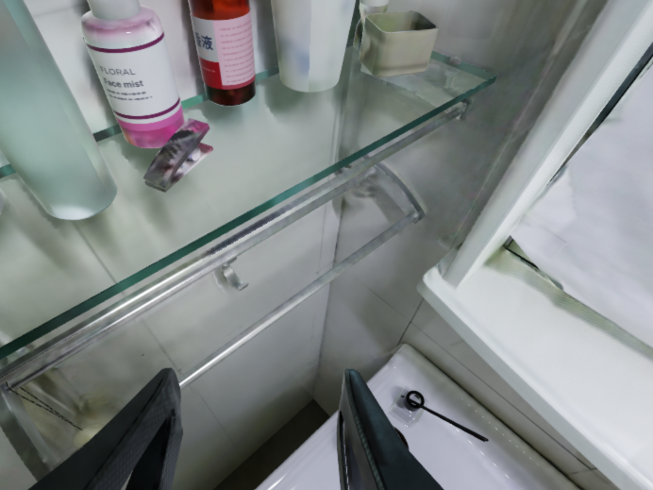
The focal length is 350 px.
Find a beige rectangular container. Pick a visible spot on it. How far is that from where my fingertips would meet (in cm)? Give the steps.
Where the fingertips would meet: pixel (256, 386), depth ≈ 11.0 cm
Beige rectangular container: pixel (395, 44), depth ≈ 27.1 cm
Forward = object depth − fingertip depth = 27.1 − 11.0 = 16.1 cm
Right of the fingertips ≈ 9.3 cm
Down from the fingertips ≈ -22.0 cm
Total distance = √(forward² + right² + down²) = √(16.1² + 9.3² + (-22.0)²) = 28.8 cm
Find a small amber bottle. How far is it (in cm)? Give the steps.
Pixel: (215, 40)
Edge pixels: (192, 25), (250, 18)
Span in pixels = √((250 − 192)² + (25 − 18)²) = 58 px
Actual span ≈ 3.8 cm
Distance = focal length × actual span / span in pixels = 350 × 3.8 / 58 = 22.9 cm
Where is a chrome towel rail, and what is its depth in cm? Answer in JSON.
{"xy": [21, 437], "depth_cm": 25.9}
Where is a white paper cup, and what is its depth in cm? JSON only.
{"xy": [304, 26], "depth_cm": 23.6}
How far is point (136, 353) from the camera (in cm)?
44.8
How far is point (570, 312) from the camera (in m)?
0.33
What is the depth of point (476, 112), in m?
0.33
